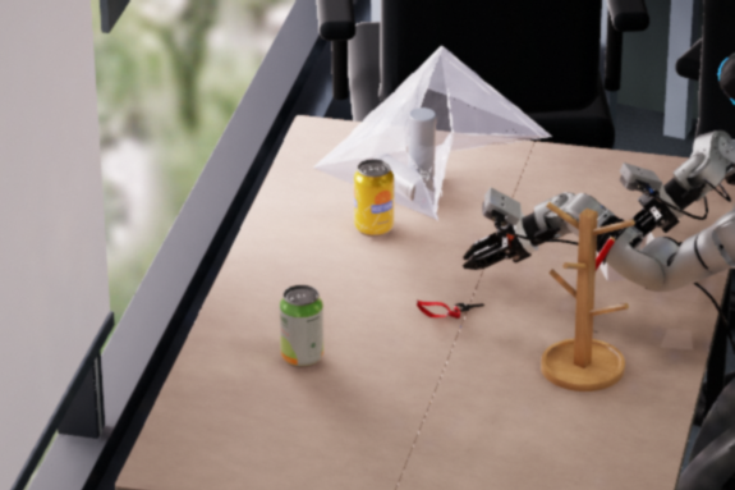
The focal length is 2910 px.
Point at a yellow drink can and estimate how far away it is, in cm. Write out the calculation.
Position in the image: (375, 209)
Opposite edges: (374, 158), (374, 236)
Size in the image = 236 − 158 = 78 px
Actual size ≈ 12.6 cm
Depth = focal length × actual size / size in the image = 2910 × 12.6 / 78 = 470.1 cm
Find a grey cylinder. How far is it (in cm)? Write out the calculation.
Position in the image: (421, 136)
Opposite edges: (423, 107), (423, 145)
Size in the image = 145 − 107 = 38 px
Actual size ≈ 6.4 cm
Depth = focal length × actual size / size in the image = 2910 × 6.4 / 38 = 490.1 cm
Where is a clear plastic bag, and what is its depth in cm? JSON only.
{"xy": [467, 118], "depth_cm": 490.2}
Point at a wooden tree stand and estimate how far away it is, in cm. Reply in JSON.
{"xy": [579, 361], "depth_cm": 436.1}
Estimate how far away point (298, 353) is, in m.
4.368
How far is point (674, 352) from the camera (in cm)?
441.3
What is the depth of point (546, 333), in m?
4.463
